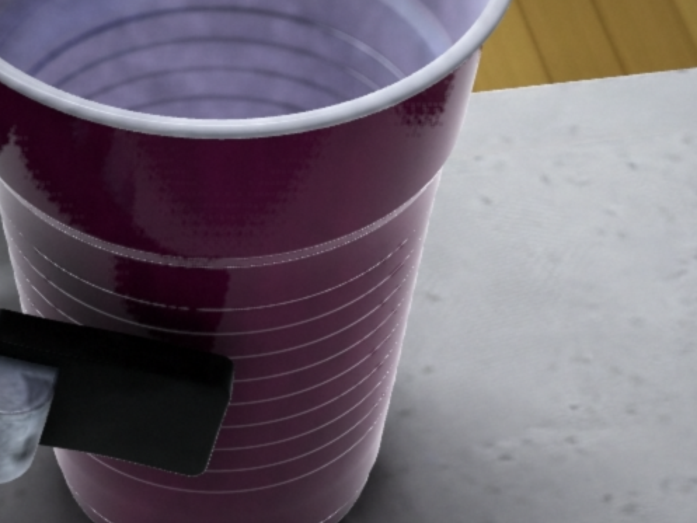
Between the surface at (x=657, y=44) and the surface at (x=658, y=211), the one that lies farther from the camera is the surface at (x=657, y=44).
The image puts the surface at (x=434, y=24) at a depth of 0.431 metres.
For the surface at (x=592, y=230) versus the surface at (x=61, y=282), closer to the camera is the surface at (x=61, y=282).
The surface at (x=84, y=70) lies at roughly 0.450 metres from the camera.
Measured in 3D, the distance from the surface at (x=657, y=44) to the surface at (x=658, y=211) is 1.380 metres.
